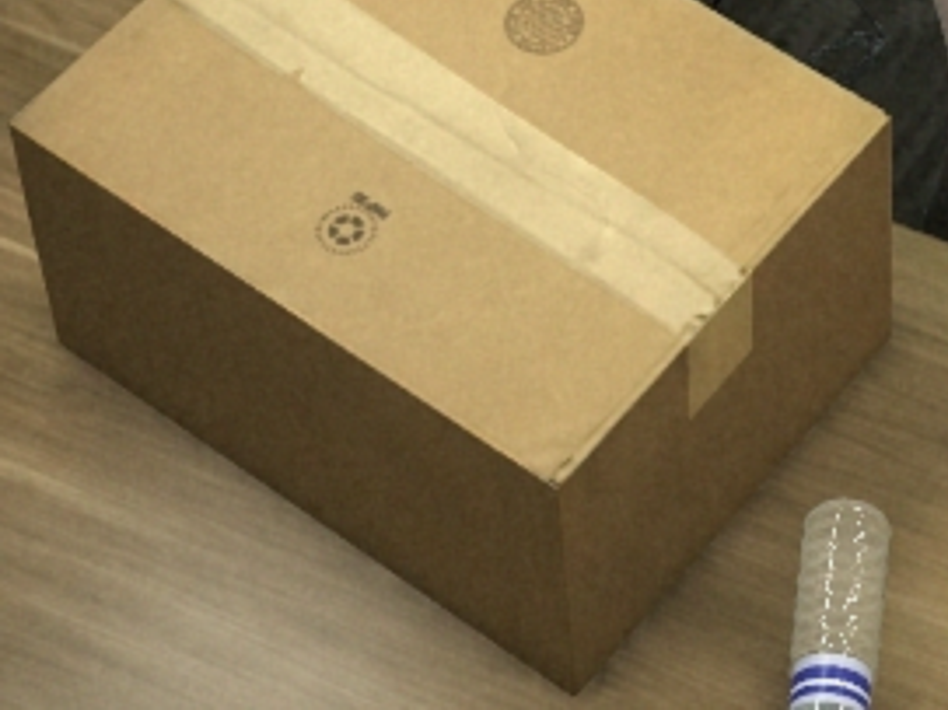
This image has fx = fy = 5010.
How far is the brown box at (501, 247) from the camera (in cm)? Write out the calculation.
Actual size ≈ 52.8 cm
Endpoints: (144, 1), (793, 449)
Size in the image = √((793 - 144)² + (449 - 1)²) = 789 px
Depth = focal length · actual size / size in the image = 5010 · 52.8 / 789 = 335.3 cm
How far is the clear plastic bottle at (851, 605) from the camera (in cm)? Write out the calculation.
Actual size ≈ 5.9 cm
Endpoints: (794, 600), (884, 609)
Size in the image = √((884 - 794)² + (609 - 600)²) = 90 px
Depth = focal length · actual size / size in the image = 5010 · 5.9 / 90 = 328.4 cm
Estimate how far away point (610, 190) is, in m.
3.237
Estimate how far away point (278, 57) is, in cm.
330.5
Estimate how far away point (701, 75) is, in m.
3.295
